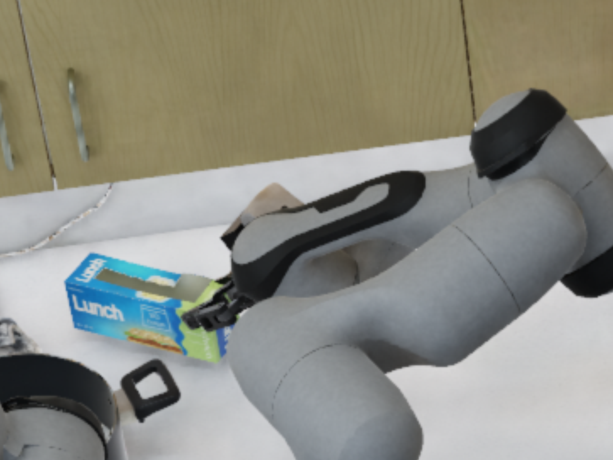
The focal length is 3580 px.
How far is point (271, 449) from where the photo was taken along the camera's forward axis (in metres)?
3.95

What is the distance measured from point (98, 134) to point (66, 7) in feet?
0.53

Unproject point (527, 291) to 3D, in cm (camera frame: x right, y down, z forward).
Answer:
(20.9, 5.8, 336.9)

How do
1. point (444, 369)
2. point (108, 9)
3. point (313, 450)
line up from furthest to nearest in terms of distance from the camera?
point (444, 369), point (108, 9), point (313, 450)

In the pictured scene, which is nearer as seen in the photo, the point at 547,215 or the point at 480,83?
the point at 547,215

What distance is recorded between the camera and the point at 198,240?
427.4 cm

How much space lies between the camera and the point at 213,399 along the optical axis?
4032 millimetres

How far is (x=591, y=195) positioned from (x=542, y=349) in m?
0.60

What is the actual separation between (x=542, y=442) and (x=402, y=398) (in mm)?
621

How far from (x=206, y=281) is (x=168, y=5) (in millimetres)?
465

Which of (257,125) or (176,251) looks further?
(176,251)

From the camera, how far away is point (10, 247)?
4.29m

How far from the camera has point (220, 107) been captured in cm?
377.6

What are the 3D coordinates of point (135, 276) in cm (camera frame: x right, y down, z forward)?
(-19.5, 5.3, 408.8)

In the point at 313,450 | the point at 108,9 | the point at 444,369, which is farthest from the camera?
the point at 444,369

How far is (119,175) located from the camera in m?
3.82

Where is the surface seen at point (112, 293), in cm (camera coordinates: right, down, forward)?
(-22.0, 7.2, 406.5)

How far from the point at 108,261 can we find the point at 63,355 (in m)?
0.12

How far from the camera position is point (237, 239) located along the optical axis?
3769 mm

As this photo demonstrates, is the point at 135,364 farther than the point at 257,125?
Yes

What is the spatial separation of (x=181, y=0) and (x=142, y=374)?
0.46 meters

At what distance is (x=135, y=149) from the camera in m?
3.80

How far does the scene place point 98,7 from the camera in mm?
3693
